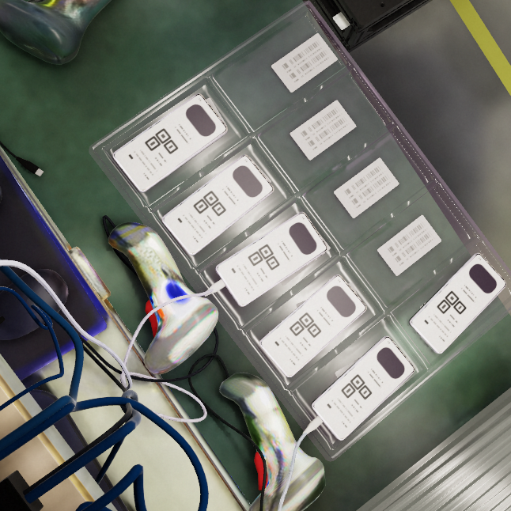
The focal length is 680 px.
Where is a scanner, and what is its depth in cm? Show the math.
Location: (176, 320)
Edge pixels: (144, 358), (210, 301)
Size in pixels = √((210 − 144)² + (358 − 301)²) = 87 px
True size ≈ 10.3 cm
Depth = focal length × true size ÷ size in pixels = 680 × 10.3 ÷ 87 = 80.5 cm
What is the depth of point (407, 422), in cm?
91.0
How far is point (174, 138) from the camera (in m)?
0.869
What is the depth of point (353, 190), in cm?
91.5
